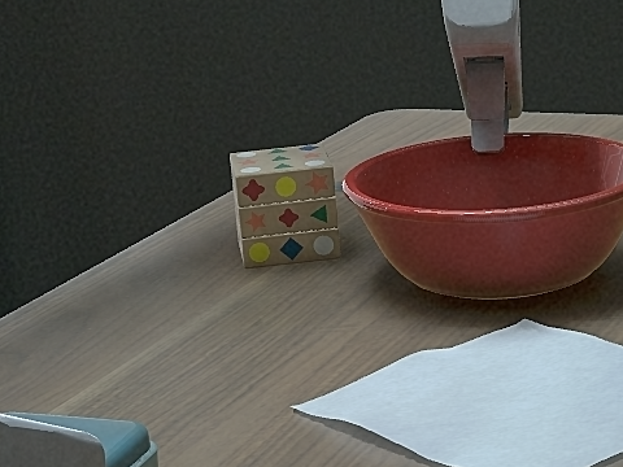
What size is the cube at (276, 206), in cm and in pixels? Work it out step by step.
Actual span ~ 5.8 cm
Edges: (235, 211), (336, 200)
Apparent span = sqrt((336 - 235)**2 + (211 - 200)**2) = 102 px
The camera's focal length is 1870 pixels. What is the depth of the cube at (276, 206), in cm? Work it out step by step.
Distance = focal length * actual span / apparent span = 1870 * 5.8 / 102 = 106.3 cm
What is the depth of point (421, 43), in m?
2.645
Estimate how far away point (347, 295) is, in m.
1.010
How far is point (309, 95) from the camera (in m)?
2.764
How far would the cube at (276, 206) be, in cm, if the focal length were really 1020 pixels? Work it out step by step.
Distance = focal length * actual span / apparent span = 1020 * 5.8 / 102 = 58.0 cm
